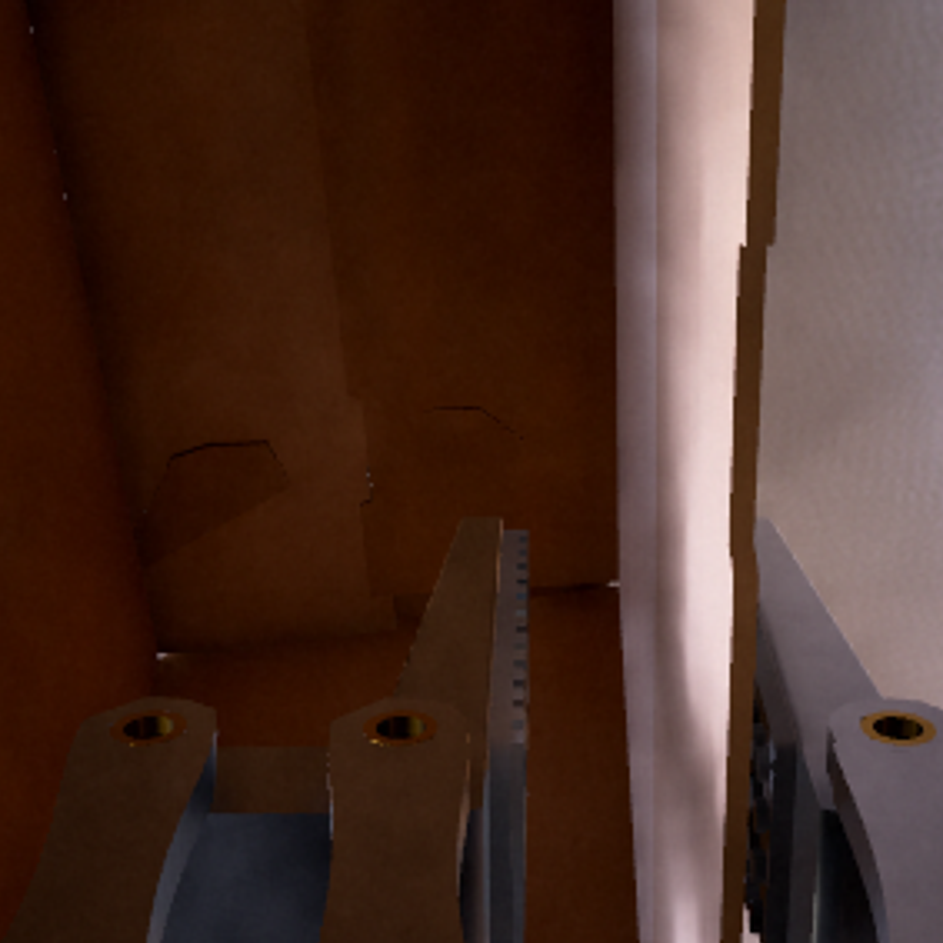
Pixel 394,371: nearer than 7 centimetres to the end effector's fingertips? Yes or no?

no

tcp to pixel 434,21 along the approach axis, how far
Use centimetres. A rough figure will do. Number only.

11

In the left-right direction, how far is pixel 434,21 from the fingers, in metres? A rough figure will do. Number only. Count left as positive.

+0.03

